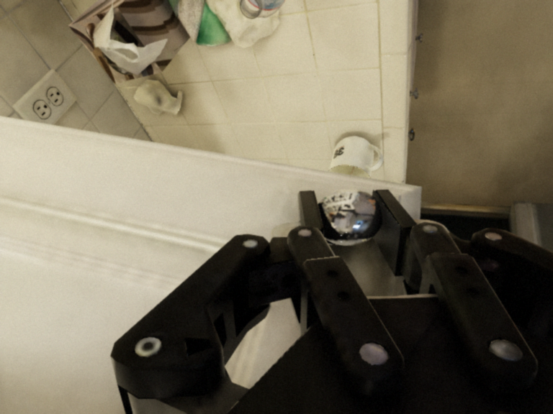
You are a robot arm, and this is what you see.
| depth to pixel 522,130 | 167.8 cm |
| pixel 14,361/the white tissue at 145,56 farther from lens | the white tissue at 145,56 |
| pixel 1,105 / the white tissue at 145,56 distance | 28.9 cm |
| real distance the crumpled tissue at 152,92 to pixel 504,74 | 141.7 cm |
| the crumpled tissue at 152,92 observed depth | 79.2 cm |
